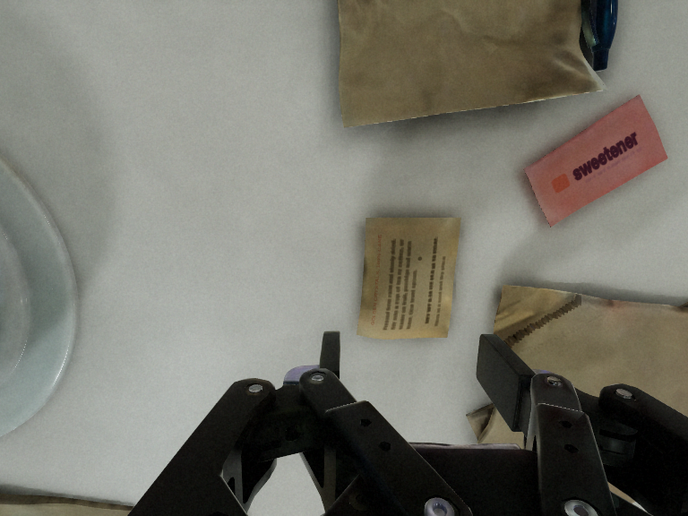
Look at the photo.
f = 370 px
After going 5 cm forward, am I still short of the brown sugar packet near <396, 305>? No
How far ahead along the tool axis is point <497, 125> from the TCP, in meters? That'd be 0.026 m.
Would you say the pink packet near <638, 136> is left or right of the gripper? Right, no doubt.
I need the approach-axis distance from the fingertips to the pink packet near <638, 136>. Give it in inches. I'd say 0.9 in.
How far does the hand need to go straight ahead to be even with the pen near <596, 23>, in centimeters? It's 1.8 cm.
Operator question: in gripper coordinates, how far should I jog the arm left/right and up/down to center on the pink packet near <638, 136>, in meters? It's 0.110 m right and 0.094 m up in the gripper's frame.
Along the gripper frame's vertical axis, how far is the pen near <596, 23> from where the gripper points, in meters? For the arm to point straight at the pen near <596, 23>, its up/down shift in the gripper frame is 0.139 m up.
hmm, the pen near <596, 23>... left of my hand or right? Should be right.
